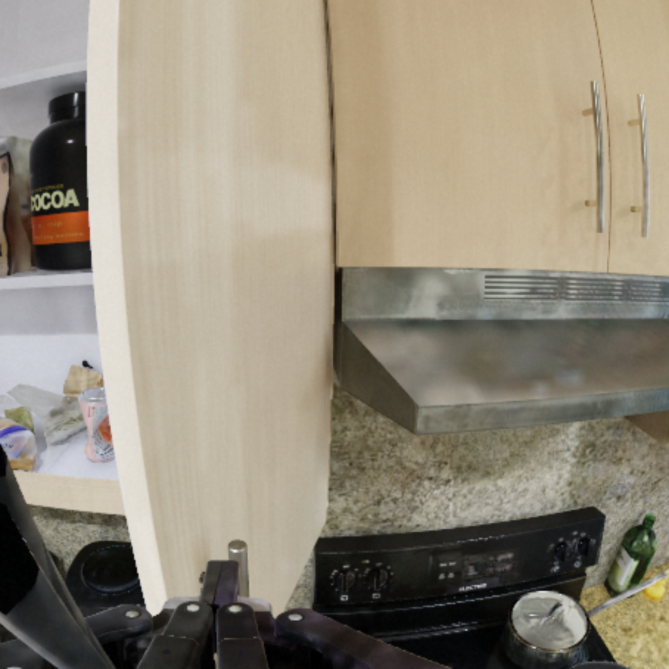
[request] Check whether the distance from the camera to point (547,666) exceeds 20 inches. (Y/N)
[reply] Y
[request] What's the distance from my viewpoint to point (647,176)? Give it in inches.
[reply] 21.4
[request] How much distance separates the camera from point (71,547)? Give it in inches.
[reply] 37.9
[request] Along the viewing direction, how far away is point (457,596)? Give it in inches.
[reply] 40.3
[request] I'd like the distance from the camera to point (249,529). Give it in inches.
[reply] 14.2
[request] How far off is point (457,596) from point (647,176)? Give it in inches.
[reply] 39.3
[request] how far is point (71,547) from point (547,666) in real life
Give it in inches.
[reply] 47.5
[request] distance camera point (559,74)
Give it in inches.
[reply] 21.0
